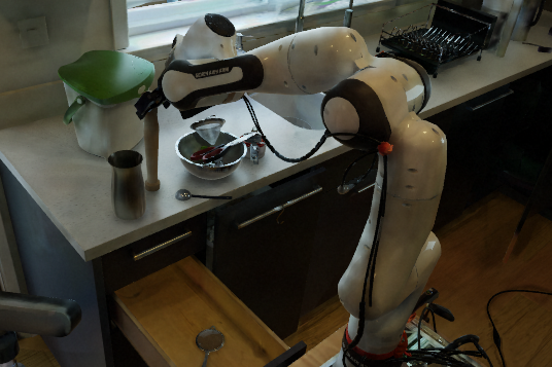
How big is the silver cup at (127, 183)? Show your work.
Actual size ≈ 17.2 cm
Edges: (125, 150), (130, 219)
Size in the image = √((130 - 125)² + (219 - 150)²) = 69 px
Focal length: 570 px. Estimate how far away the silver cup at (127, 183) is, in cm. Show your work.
Distance = focal length × actual size / size in the image = 570 × 17.2 / 69 = 142.1 cm
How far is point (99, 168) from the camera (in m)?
1.578
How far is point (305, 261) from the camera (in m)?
1.977
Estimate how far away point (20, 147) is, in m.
1.619
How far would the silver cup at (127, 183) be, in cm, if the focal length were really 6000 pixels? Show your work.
Distance = focal length × actual size / size in the image = 6000 × 17.2 / 69 = 1495.7 cm
